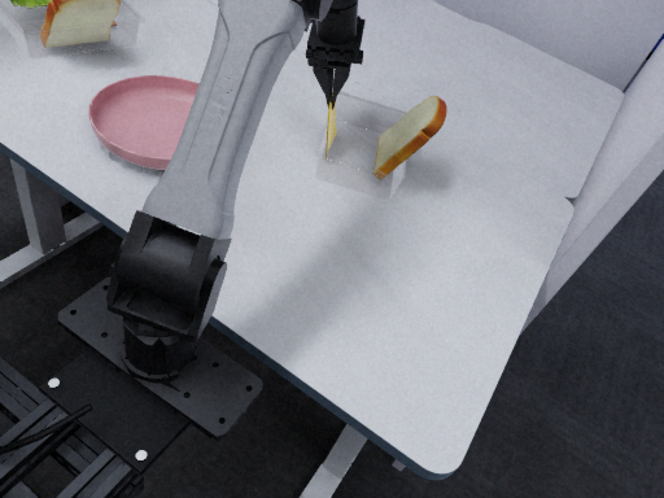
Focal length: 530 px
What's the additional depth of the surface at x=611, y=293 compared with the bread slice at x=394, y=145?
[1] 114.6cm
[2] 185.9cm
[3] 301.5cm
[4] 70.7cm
1
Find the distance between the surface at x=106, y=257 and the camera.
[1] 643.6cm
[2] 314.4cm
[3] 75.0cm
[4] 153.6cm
4
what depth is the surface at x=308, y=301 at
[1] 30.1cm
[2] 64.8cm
2
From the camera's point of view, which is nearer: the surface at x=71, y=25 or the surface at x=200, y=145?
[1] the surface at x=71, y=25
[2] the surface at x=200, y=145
2
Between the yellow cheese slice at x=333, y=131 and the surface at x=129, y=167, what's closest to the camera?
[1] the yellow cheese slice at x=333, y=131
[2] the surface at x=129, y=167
2
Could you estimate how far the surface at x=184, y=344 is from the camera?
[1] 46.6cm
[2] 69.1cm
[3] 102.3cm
1
